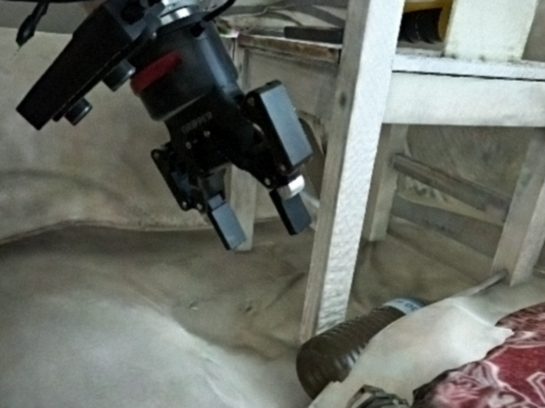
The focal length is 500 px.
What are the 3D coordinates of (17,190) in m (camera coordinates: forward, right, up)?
(0.534, -0.277, 0.014)

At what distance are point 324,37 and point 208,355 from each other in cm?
33.2

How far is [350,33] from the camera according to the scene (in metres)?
0.39

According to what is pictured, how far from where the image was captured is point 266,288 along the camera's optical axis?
0.60 meters

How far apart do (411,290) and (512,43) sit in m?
0.34

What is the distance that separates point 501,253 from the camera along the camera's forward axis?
0.56m

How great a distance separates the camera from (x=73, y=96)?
30.4 cm

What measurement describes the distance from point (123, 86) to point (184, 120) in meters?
0.33

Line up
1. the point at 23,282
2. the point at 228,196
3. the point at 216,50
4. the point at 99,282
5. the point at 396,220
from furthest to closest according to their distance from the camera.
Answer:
the point at 396,220, the point at 228,196, the point at 99,282, the point at 23,282, the point at 216,50

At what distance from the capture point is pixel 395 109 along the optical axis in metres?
0.41

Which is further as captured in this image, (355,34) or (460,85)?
(460,85)

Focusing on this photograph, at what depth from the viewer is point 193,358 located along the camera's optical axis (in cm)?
38.1

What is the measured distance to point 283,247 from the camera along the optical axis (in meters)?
0.75

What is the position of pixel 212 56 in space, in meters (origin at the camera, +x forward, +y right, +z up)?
(0.347, -0.041, 0.101)

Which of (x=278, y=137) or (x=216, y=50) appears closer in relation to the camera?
(x=278, y=137)

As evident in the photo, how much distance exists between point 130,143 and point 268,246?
248mm

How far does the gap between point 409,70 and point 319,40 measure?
152mm

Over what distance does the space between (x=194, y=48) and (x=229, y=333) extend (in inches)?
12.19

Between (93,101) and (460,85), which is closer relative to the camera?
(460,85)

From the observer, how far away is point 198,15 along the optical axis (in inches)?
13.50

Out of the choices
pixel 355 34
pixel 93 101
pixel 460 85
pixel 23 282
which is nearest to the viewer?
pixel 355 34

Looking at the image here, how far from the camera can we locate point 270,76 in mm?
554

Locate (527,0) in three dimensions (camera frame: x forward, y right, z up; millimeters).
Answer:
(435, 213, 170)
